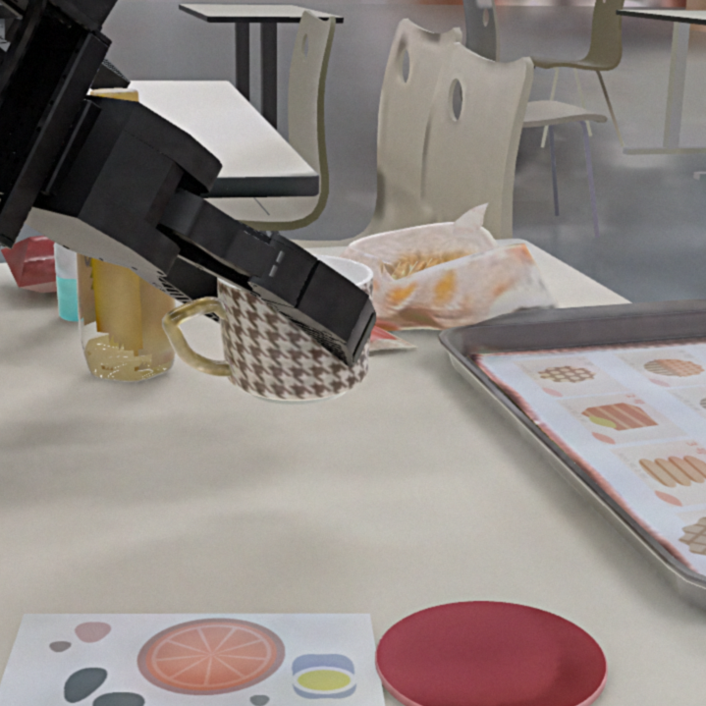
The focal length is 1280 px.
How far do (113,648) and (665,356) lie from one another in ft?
1.601

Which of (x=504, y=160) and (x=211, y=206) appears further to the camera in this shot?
(x=504, y=160)

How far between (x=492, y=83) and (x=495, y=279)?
109.3 cm

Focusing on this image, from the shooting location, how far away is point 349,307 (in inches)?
22.74

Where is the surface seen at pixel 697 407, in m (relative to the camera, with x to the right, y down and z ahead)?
(0.207, 0.032, 0.767)

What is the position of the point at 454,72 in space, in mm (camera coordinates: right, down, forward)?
(164, -455, 2063)

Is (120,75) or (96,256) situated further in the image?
(120,75)

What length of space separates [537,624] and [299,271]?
18.1cm

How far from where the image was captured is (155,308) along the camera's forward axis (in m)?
0.823

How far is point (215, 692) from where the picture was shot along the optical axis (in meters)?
0.483

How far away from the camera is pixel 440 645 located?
51.1 centimetres

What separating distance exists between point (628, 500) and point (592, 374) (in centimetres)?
20.3

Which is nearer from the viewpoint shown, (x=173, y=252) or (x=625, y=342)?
(x=173, y=252)

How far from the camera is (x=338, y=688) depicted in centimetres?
48.5

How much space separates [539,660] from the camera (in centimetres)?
50.0

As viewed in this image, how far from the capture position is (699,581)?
1.727 ft

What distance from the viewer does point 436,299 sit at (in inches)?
35.96
